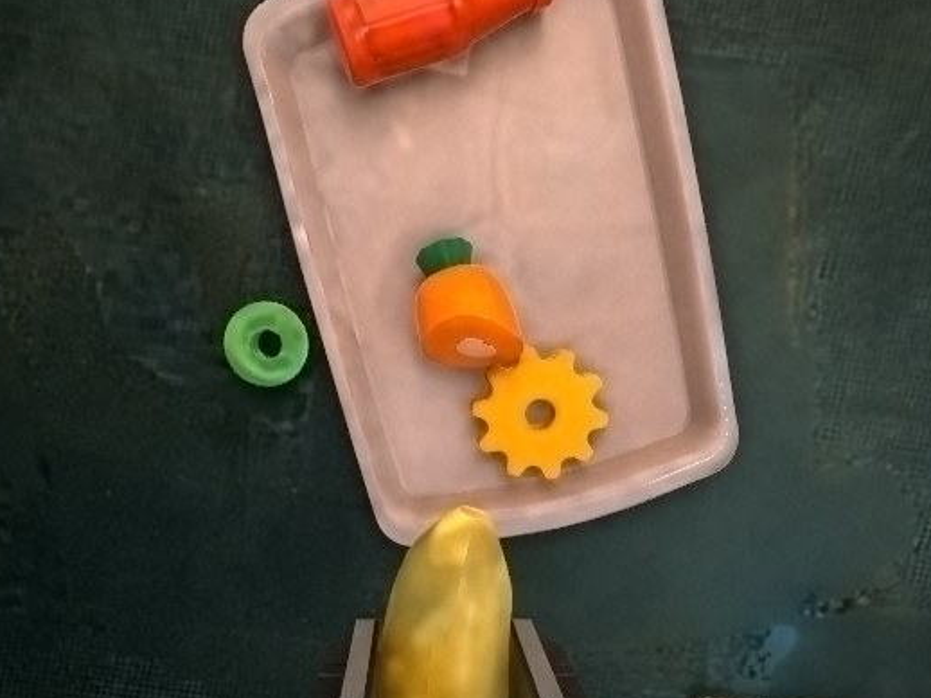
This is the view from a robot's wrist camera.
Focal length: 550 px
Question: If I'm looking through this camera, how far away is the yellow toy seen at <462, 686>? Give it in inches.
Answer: It's roughly 5 in from the lens.

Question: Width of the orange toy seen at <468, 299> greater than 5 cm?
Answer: Nope.

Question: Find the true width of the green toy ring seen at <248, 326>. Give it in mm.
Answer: Probably around 33 mm.

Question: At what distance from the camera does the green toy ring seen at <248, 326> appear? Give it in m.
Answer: Approximately 0.21 m.

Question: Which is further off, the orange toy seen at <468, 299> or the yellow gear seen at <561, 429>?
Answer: The yellow gear, it's more distant.

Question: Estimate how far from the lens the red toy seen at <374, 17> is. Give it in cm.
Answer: Maybe 18 cm.

